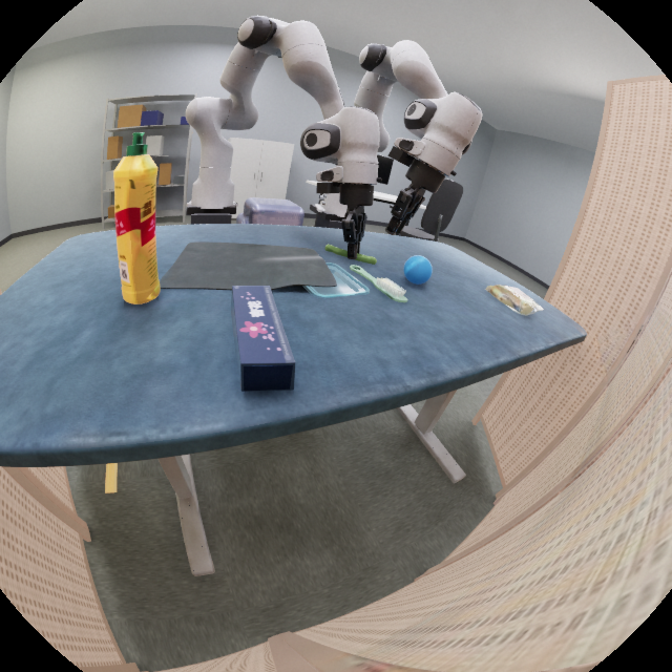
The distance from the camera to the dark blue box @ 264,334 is 11.2 inches.
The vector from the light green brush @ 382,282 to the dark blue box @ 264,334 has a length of 12.0 inches.
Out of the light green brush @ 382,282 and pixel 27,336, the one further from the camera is the light green brush @ 382,282.
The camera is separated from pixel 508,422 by 41.2 inches.
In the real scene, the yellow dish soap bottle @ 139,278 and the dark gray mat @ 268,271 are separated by 8.8 inches, point to point.
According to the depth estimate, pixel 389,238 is 37.2 inches from the camera.
